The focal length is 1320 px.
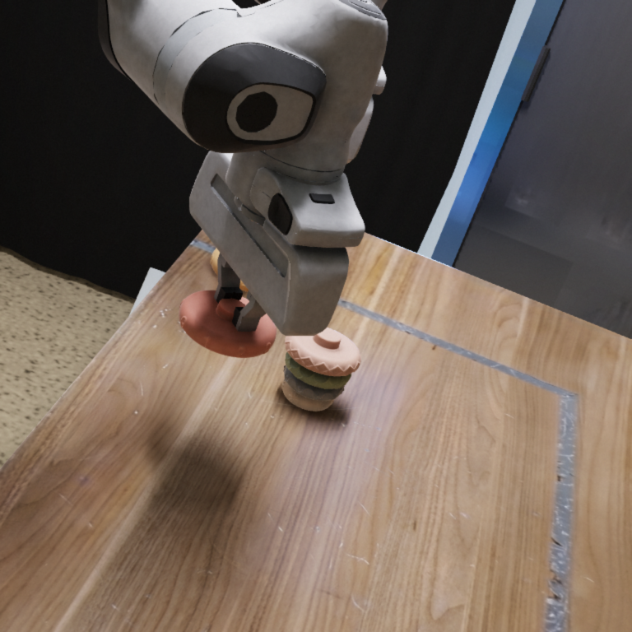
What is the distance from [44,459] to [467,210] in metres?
1.921

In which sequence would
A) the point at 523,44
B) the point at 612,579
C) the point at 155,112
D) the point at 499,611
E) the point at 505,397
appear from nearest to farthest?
the point at 499,611, the point at 612,579, the point at 505,397, the point at 523,44, the point at 155,112

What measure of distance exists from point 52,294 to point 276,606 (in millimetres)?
2129

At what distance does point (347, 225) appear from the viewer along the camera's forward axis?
1009 mm

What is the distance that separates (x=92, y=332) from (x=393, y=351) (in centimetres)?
162.9

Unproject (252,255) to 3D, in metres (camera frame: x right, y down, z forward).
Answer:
(-0.052, -0.049, 1.066)

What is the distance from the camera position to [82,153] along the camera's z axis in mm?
2965

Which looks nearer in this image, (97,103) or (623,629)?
(623,629)

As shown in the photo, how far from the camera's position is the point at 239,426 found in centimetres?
121.3

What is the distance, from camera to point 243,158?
1.026 metres

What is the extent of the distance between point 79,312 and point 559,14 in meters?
1.246

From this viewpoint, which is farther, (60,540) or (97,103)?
(97,103)

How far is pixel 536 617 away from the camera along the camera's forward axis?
3.634ft

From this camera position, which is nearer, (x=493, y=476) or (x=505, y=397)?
(x=493, y=476)

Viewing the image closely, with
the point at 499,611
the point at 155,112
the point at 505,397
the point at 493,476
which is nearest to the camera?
the point at 499,611

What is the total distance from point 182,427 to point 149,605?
240 millimetres

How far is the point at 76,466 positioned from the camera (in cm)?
108.5

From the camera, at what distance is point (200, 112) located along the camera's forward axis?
3.033 feet

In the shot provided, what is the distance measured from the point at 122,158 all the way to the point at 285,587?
2053 mm

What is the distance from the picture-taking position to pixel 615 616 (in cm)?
114.5

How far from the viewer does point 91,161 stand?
297.1 centimetres

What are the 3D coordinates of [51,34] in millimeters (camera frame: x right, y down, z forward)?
(-578, -614, 2878)

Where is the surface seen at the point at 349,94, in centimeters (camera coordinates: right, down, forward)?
(2.5, -16.6, 98.6)
